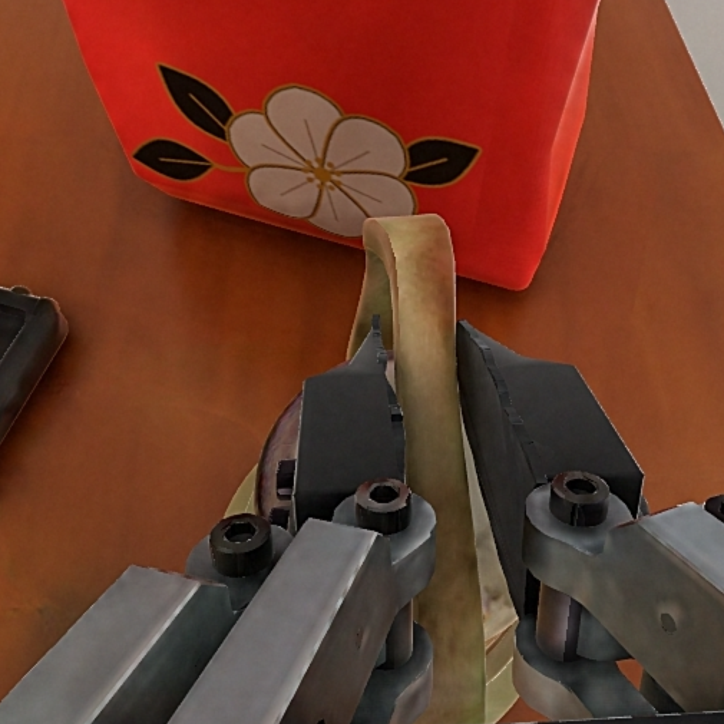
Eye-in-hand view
<question>What distance is the point at <485, 495> from the camera at?</question>
<answer>It's roughly 9.9cm from the lens.</answer>
<question>Taking the point at <250, 482> as the closer one, how much farther is the point at <437, 165>?</question>
<answer>by 11.4cm</answer>
<question>How far into the scene is the point at <274, 139>, counting from the camera?</question>
<answer>Around 34.7cm.</answer>
<question>Find the depth of the point at <479, 154>.</question>
<answer>It's 31.8cm away.</answer>
<question>Can you tell how far the point at <475, 354> is from the camera?</question>
<answer>It's about 10.4cm away.</answer>
<question>Quick one: depth of the point at <261, 194>?</question>
<answer>Roughly 38.2cm from the viewpoint.</answer>
